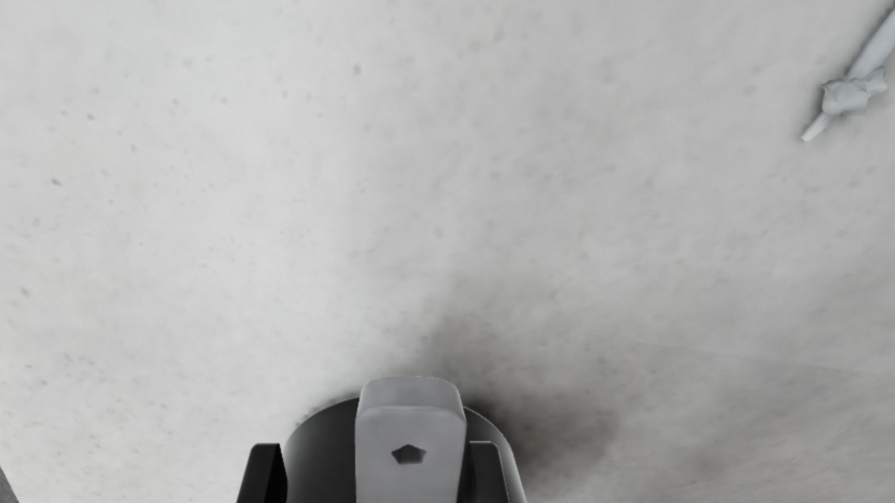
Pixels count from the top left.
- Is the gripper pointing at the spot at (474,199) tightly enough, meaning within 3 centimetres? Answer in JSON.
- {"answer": false}
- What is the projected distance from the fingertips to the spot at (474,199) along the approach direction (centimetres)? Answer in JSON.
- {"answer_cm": 5.9}
